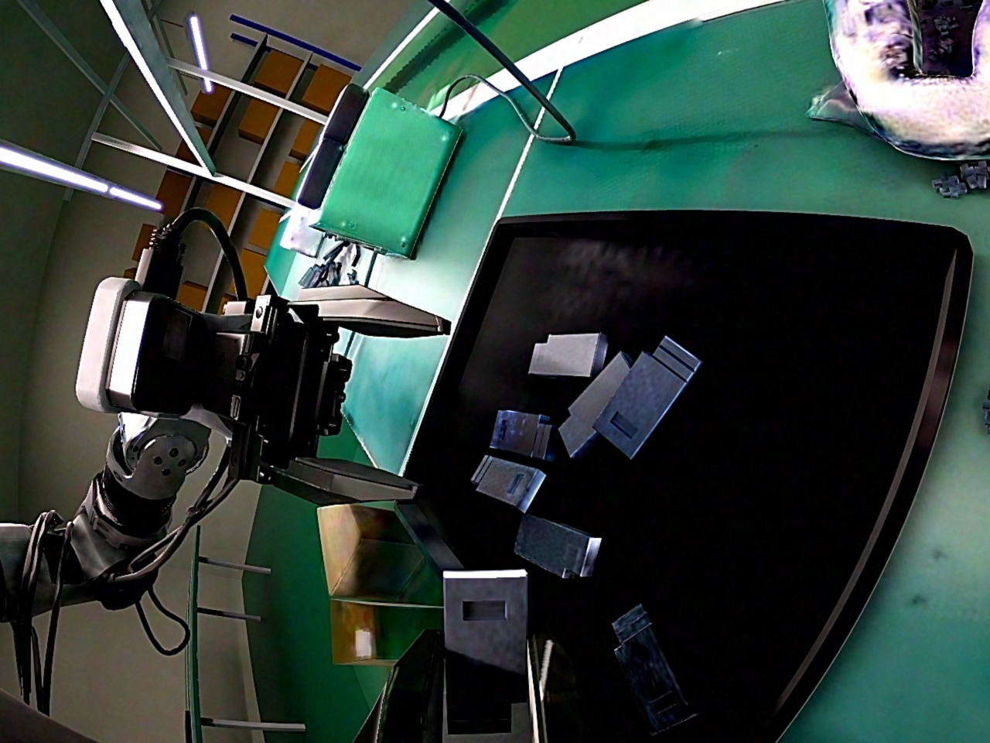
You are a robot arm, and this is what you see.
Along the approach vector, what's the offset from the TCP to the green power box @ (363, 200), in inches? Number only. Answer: 13
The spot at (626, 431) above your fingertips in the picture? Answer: yes
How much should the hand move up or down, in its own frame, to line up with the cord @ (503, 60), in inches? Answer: up by 6
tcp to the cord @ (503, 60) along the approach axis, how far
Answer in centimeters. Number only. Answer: 12
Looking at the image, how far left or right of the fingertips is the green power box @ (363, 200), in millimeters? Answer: left by 112
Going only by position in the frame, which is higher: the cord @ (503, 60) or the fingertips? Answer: the cord @ (503, 60)
